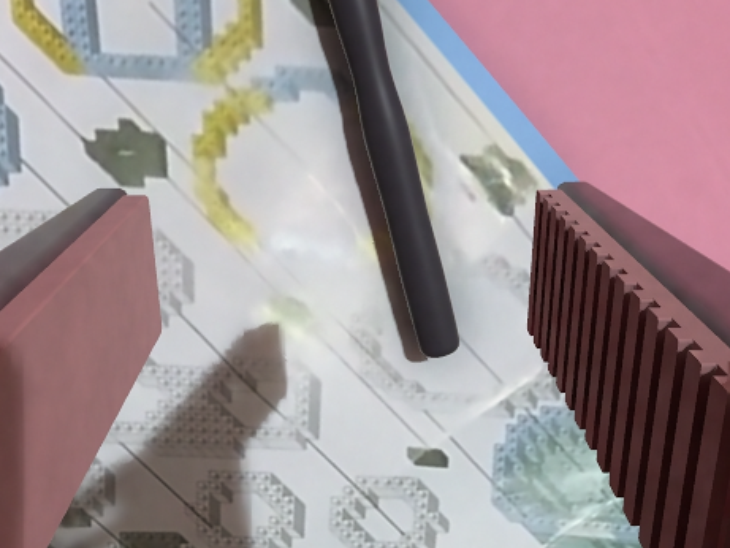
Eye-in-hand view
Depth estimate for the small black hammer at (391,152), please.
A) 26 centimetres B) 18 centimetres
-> B)
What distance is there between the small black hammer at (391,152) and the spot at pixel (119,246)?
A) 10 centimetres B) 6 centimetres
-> A)
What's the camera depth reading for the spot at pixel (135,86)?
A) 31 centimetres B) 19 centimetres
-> B)
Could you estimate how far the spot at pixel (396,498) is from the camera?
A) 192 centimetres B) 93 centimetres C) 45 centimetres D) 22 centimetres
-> D)
